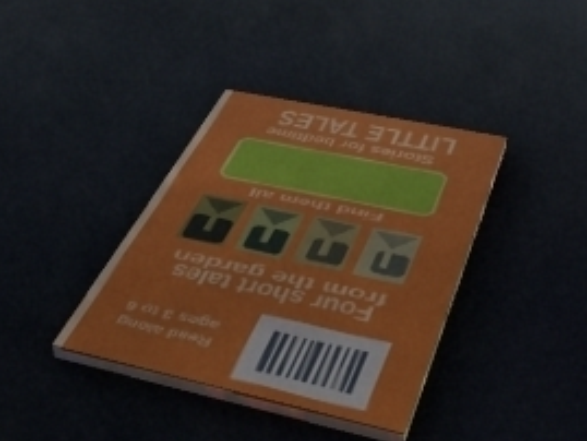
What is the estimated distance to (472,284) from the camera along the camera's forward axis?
1.661ft

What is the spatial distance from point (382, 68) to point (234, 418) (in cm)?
25.2

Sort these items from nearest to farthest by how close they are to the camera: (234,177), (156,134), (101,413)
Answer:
(101,413), (234,177), (156,134)

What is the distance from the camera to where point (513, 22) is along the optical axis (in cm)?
67.4

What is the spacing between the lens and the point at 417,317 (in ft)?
1.576

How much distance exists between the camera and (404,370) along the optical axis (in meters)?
0.458

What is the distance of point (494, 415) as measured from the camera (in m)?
0.450

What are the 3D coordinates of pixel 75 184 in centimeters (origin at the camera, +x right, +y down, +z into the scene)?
(-10.1, -1.7, 55.7)

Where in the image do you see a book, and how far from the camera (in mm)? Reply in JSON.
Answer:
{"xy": [302, 219], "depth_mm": 528}

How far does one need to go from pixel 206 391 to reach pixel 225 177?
0.128 m

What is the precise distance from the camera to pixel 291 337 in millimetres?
471

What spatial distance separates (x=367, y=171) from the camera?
1.822ft

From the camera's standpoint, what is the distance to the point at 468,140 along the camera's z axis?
575 millimetres

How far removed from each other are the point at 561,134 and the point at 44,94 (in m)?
0.255

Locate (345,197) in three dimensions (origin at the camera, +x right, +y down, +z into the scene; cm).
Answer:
(2.3, -1.0, 54.0)

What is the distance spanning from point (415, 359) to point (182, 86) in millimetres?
226

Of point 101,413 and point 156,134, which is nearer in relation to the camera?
point 101,413
